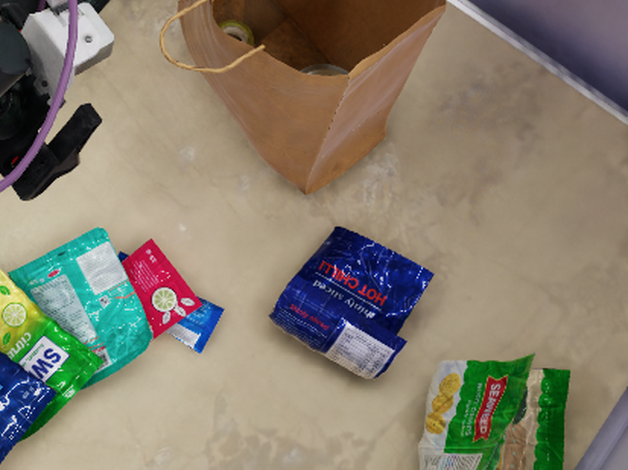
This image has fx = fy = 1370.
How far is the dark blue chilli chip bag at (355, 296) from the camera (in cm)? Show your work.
Physical size ≈ 13.1 cm
Edge pixels: (323, 354), (383, 246)
Size in pixels = sqrt((383 - 323)^2 + (354 - 246)^2) = 124 px
Depth = focal length * physical size / size in pixels = 1370 * 13.1 / 124 = 144.7 cm
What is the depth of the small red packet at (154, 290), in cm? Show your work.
Physical size ≈ 8.5 cm
Edge pixels: (130, 255), (177, 322)
Size in pixels = sqrt((177 - 130)^2 + (322 - 255)^2) = 82 px
Depth = focal length * physical size / size in pixels = 1370 * 8.5 / 82 = 142.0 cm
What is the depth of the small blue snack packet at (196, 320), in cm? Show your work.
Physical size ≈ 5.3 cm
Edge pixels: (182, 343), (209, 301)
Size in pixels = sqrt((209 - 182)^2 + (343 - 301)^2) = 50 px
Depth = focal length * physical size / size in pixels = 1370 * 5.3 / 50 = 145.2 cm
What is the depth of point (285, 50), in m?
1.551
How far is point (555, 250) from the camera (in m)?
1.496
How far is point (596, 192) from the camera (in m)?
1.520
